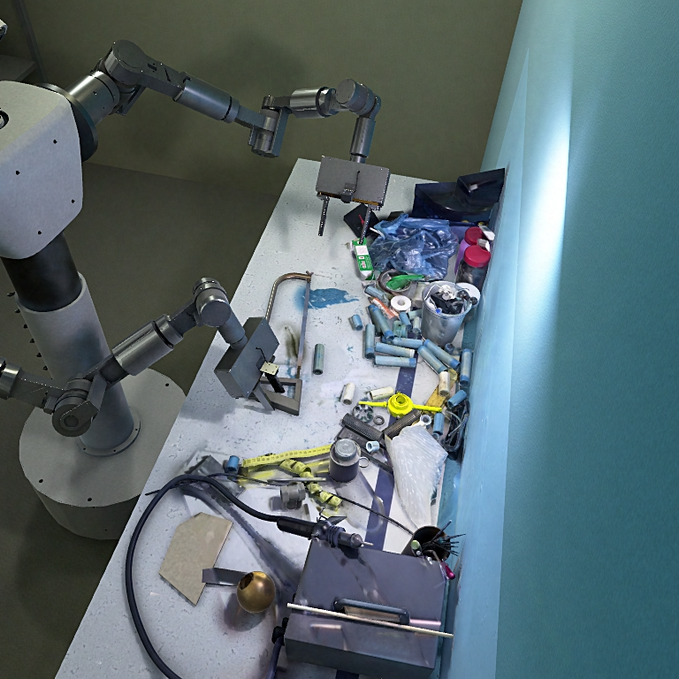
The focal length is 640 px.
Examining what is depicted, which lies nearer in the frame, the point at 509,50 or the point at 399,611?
the point at 399,611

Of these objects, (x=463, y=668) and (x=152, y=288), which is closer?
(x=463, y=668)

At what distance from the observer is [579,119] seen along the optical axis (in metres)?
0.856

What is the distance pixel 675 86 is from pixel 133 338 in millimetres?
990

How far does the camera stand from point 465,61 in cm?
251.5

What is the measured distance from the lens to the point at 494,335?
4.189 feet

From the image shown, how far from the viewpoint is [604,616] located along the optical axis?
435 mm

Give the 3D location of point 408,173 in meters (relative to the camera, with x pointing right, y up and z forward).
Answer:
(0.315, 0.762, 2.946)

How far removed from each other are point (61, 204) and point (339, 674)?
1044mm

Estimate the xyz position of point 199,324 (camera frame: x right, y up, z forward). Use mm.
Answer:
(-262, 29, 1201)

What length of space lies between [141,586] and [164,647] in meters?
0.123

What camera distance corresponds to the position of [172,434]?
55.63 inches

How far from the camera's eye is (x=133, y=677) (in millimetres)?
1095

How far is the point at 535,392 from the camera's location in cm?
79.3

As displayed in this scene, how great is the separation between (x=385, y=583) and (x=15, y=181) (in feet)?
3.180

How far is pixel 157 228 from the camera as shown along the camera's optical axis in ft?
9.820
